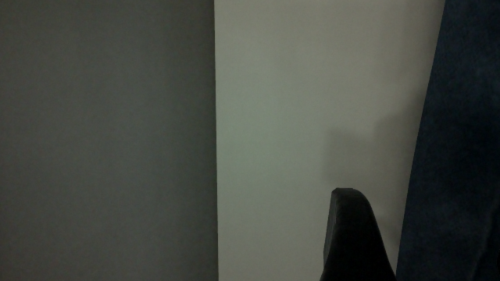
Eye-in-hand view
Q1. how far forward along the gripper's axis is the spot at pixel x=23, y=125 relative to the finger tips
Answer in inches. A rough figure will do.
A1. 3 inches

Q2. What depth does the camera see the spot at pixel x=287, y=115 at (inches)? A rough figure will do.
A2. 7 inches

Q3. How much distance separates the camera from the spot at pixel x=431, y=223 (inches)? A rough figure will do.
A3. 5 inches

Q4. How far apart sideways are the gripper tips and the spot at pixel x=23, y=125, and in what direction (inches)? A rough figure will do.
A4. left: 5 inches

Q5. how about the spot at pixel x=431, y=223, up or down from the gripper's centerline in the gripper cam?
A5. down

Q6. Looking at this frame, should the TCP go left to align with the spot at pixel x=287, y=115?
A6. yes

